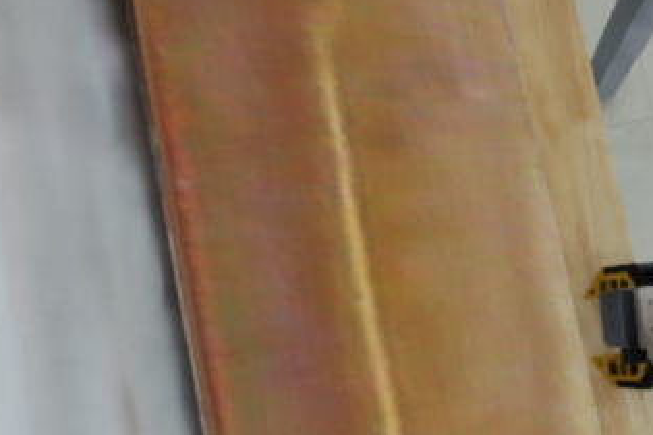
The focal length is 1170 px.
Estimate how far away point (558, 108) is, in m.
1.011
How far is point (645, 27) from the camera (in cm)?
145.1
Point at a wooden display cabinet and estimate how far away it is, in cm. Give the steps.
Position in the image: (320, 77)
Edges: (168, 239), (541, 158)
Size in the image = √((541 - 168)² + (239 - 158)²) = 382 px
True size ≈ 19.9 cm
Depth = focal length × true size / size in the image = 1170 × 19.9 / 382 = 61.0 cm
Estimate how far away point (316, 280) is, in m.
0.607
